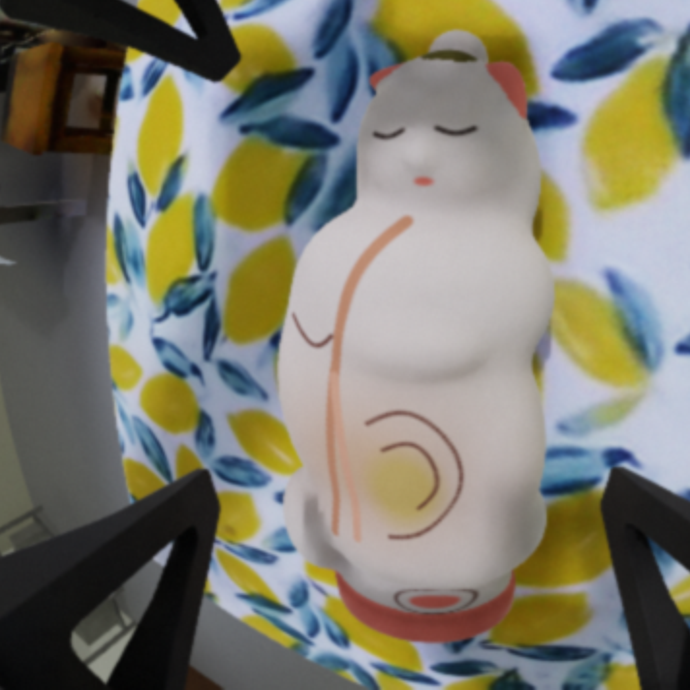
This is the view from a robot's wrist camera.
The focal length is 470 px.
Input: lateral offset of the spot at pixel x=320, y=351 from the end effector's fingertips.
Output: 0.027 m to the left
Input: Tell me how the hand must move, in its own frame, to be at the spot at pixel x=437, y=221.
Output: 0.008 m to the right / 0.056 m up / 0.045 m forward
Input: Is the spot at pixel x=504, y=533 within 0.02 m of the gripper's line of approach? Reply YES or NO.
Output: NO
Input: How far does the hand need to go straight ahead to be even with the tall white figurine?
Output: roughly 0.034 m
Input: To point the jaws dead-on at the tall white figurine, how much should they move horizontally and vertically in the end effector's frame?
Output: 0.001 m to the right / 0.039 m up
